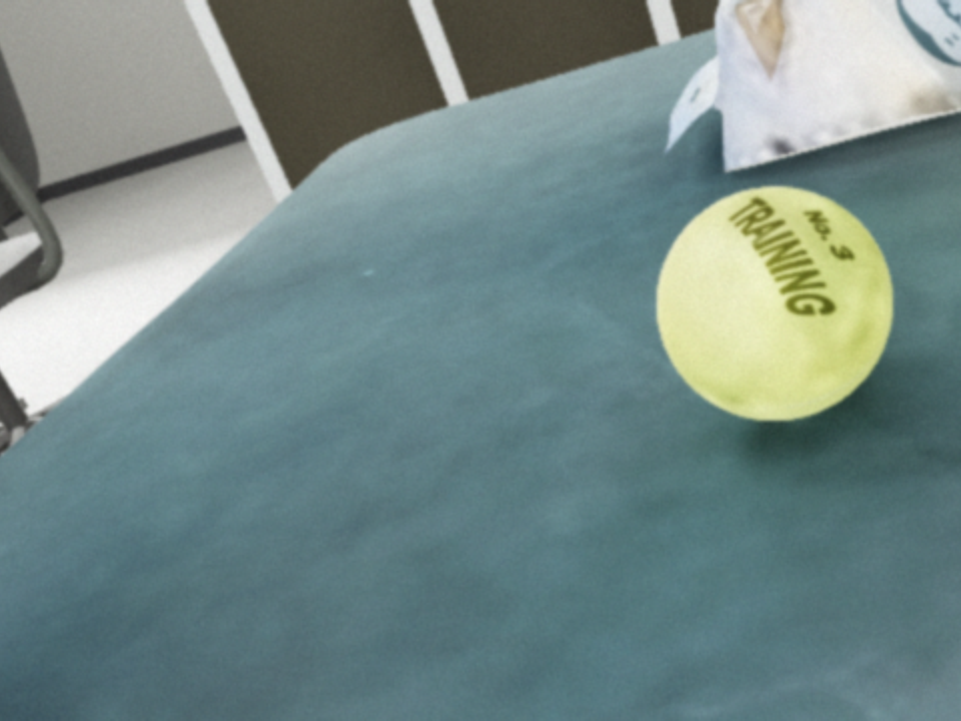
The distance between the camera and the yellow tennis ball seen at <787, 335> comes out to 29.3 cm.
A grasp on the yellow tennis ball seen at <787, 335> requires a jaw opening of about 6.4 cm.
